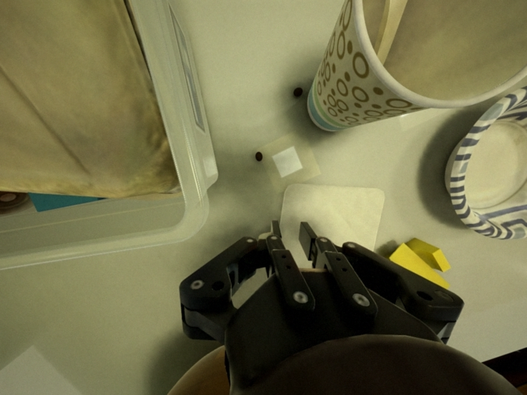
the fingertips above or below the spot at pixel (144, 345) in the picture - above
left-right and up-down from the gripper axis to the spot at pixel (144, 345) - 205 millimeters left and 199 millimeters down
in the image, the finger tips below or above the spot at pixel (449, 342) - above
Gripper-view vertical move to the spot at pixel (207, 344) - down
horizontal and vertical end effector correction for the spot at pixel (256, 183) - 35 millimeters left and 45 millimeters up
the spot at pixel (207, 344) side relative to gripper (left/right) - left
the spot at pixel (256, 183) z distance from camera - 188 millimeters
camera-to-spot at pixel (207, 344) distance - 234 millimeters
